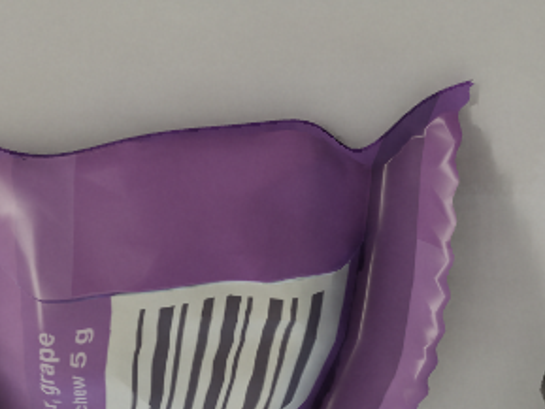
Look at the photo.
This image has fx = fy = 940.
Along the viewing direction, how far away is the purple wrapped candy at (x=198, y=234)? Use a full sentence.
Seen from the camera, the purple wrapped candy at (x=198, y=234) lies at a depth of 9.8 cm.
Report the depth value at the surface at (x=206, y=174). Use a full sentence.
Measured from the camera, the surface at (x=206, y=174) is 9.9 cm away.
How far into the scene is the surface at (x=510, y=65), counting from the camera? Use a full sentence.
The picture puts the surface at (x=510, y=65) at a depth of 9.9 cm.
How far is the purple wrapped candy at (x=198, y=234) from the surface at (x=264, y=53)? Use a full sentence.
Measured point to point, the purple wrapped candy at (x=198, y=234) and the surface at (x=264, y=53) are 2.0 cm apart.
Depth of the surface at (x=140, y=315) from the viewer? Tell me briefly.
The depth of the surface at (x=140, y=315) is 9.8 cm.
